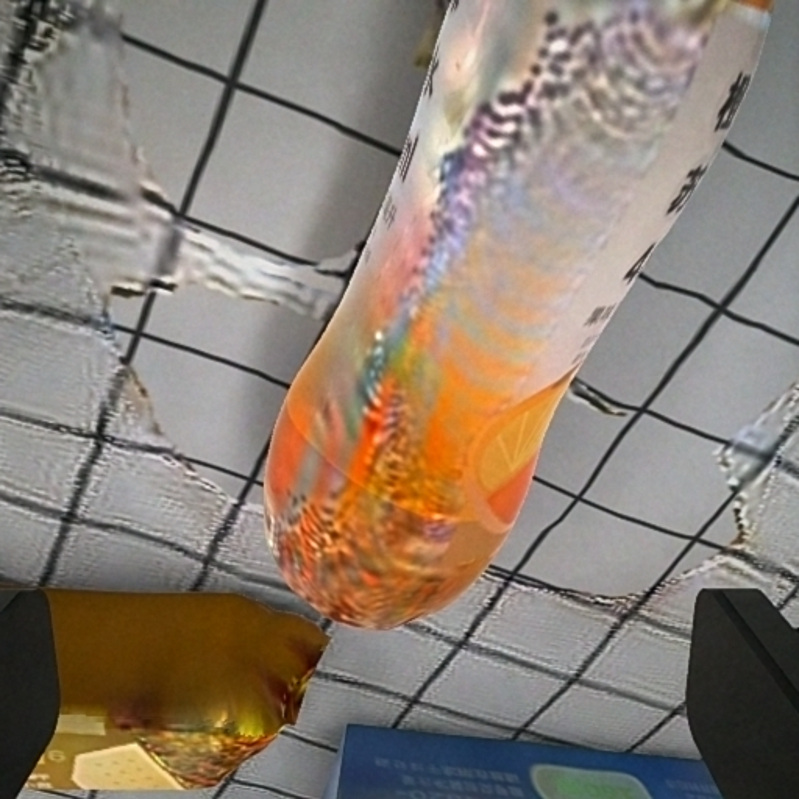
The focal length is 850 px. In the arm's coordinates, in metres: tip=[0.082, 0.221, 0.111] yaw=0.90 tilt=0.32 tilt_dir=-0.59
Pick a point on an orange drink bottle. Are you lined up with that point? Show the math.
Orange drink bottle: pixel (507, 195)
Where the gripper would land: (373, 355)
Gap right in the picture ≈ 0.024 m
Gap up in the picture ≈ 0.039 m
Picture right, in the arm's axes = (cos(yaw), sin(yaw)) = (cos(0.90), sin(0.90)) = (0.622, 0.783)
Picture up, in the arm's axes = (-sin(yaw), cos(yaw)) = (-0.783, 0.622)
Move = gap right · picture right + gap up · picture up = 0.024 · (0.622, 0.783) + 0.039 · (-0.783, 0.622) = (-0.016, 0.043) m
Goal = tip + move = (0.082, 0.221) + (-0.016, 0.043) = (0.066, 0.264) m
Distance to move = √((-0.016)² + 0.043²) = 0.046 m
Lined up (within 0.02 m)? 0.046 ≥ 0.02, so no
